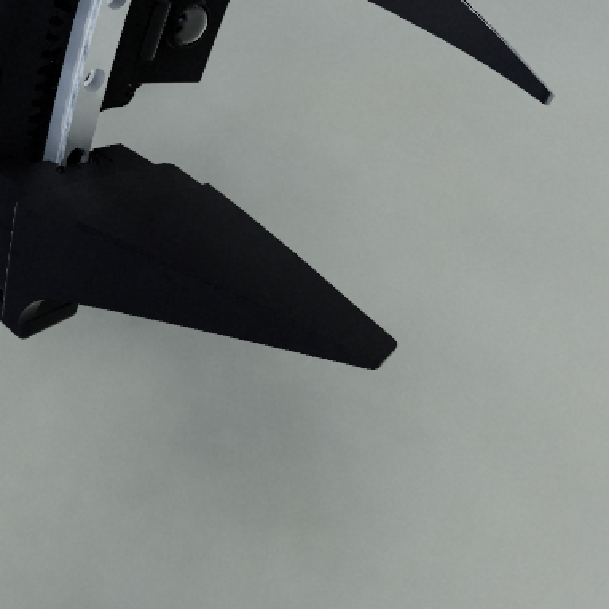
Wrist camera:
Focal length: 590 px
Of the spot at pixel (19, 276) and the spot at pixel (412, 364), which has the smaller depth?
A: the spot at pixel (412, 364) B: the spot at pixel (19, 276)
B
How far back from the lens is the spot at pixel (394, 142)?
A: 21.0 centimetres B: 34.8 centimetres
B
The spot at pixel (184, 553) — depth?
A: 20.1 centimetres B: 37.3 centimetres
A
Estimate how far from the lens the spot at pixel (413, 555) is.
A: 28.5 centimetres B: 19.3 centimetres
B
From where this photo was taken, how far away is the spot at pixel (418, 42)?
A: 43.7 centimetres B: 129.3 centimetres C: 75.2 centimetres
A
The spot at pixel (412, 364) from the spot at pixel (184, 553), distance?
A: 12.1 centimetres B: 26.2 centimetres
A
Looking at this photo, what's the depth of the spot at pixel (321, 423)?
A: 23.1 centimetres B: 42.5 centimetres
A
